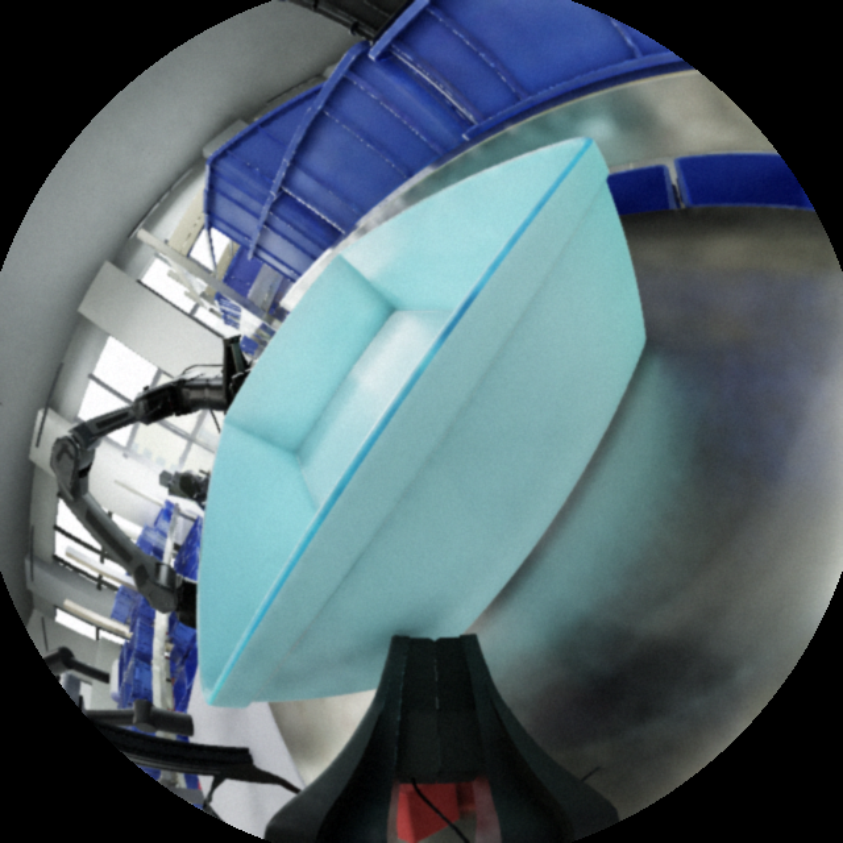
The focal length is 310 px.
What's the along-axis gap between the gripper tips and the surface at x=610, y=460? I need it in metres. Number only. 0.043
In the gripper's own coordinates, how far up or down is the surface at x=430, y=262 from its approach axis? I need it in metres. 0.164 up
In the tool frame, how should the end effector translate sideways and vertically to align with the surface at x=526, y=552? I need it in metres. 0.040 right and 0.013 up
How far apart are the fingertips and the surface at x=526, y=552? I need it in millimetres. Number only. 53
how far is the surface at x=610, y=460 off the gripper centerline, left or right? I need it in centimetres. 8.1 right
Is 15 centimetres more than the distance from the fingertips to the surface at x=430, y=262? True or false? False
